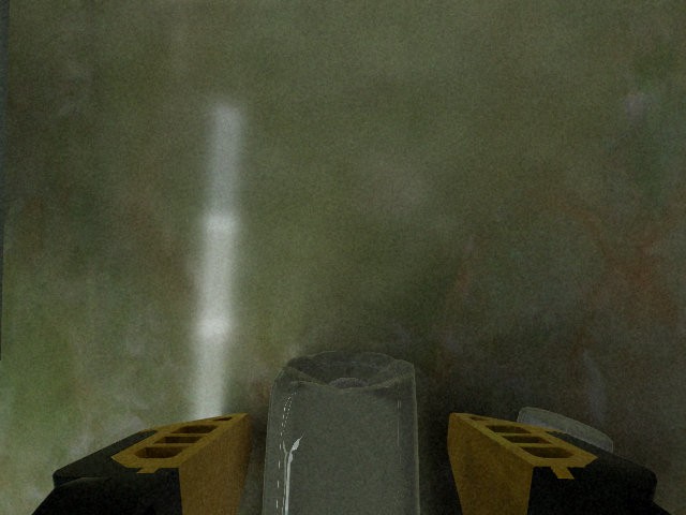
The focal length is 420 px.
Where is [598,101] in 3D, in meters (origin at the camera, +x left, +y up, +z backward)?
(-0.095, 0.058, -0.158)

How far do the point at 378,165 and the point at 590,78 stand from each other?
8.4cm

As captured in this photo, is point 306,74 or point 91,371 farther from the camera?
point 91,371

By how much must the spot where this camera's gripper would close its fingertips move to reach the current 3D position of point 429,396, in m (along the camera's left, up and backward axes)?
(-0.033, 0.005, -0.023)

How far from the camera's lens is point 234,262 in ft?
0.60

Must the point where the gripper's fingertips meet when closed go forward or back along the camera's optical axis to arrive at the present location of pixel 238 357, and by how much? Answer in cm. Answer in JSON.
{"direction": "forward", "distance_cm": 3.4}

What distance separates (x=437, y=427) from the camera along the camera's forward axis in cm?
17.5

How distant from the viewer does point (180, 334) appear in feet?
0.62

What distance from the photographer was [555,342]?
0.17 meters

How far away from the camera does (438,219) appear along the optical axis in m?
0.17

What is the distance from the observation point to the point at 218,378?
18.7 cm

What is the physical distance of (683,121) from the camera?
0.506ft

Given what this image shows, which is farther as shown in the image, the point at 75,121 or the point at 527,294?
the point at 75,121

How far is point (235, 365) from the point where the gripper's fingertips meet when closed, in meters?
0.06

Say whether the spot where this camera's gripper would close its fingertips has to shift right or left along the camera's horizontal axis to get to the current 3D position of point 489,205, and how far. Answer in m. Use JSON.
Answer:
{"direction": "right", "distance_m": 0.055}

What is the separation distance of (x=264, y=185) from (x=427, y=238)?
0.07m

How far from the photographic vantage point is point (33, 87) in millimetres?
190

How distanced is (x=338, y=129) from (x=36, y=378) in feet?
0.60

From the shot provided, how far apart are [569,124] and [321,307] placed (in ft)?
0.39

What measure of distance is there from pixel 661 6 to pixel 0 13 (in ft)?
0.90

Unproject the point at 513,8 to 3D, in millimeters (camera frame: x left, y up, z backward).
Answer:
(-64, 94, -160)

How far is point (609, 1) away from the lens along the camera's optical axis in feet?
0.51

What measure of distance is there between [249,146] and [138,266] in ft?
0.24

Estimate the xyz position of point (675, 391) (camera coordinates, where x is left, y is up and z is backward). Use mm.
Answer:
(-126, -51, -161)

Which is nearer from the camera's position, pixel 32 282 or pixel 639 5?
pixel 639 5
